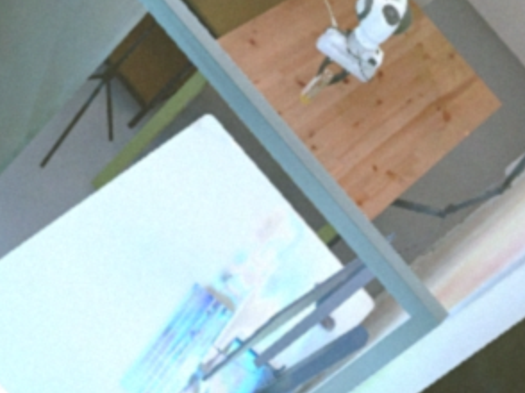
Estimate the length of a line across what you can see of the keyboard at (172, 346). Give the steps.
Real size ≈ 13.5 cm
Edges: (156, 334), (197, 365)
Size in pixels = √((197 − 156)² + (365 − 334)²) = 51 px
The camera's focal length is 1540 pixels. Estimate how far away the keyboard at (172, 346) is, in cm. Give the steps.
Distance = focal length × real size / size in pixels = 1540 × 13.5 / 51 = 407.6 cm
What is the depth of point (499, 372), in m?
5.195
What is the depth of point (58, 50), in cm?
461.3
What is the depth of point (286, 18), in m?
5.089
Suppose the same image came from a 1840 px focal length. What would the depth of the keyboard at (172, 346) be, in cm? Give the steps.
Distance = focal length × real size / size in pixels = 1840 × 13.5 / 51 = 487.1 cm
